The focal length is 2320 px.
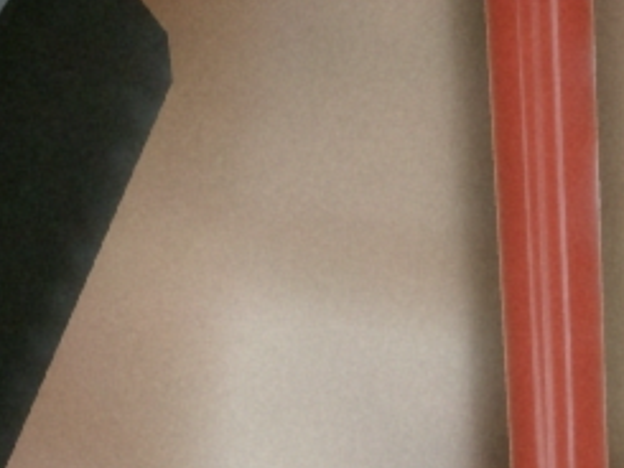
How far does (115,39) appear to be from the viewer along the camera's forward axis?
12.4 centimetres

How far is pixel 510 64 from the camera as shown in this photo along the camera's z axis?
0.542 feet

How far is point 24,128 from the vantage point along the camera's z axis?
107 mm

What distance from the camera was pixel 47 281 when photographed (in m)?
0.10
